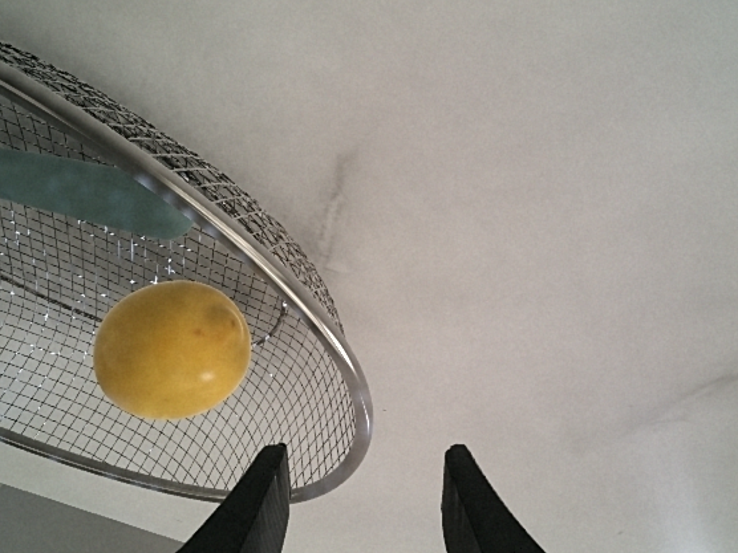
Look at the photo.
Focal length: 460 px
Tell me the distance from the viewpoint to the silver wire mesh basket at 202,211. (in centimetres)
10.6 centimetres.
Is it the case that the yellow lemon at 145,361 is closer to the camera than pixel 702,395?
Yes.
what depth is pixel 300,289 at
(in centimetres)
11.8 centimetres.
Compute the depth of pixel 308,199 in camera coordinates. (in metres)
0.179 metres.
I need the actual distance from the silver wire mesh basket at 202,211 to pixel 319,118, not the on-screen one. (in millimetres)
67 millimetres.
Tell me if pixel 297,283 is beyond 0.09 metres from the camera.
Yes.
